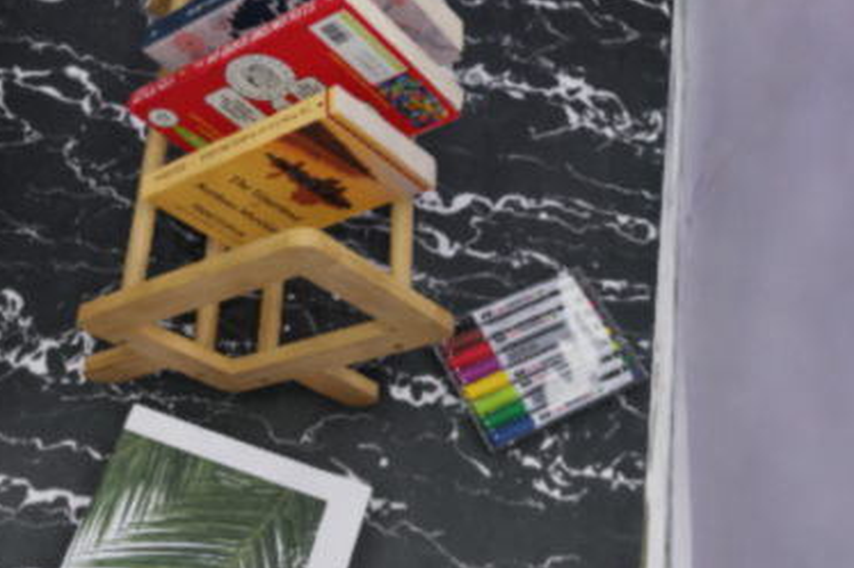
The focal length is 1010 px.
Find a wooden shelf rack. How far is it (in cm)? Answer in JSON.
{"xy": [117, 311], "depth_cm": 62.6}
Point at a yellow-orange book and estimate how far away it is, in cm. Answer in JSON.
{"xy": [240, 188], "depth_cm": 69.0}
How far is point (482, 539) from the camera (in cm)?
72.1
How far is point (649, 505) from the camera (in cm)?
76.5
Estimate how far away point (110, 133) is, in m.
0.84
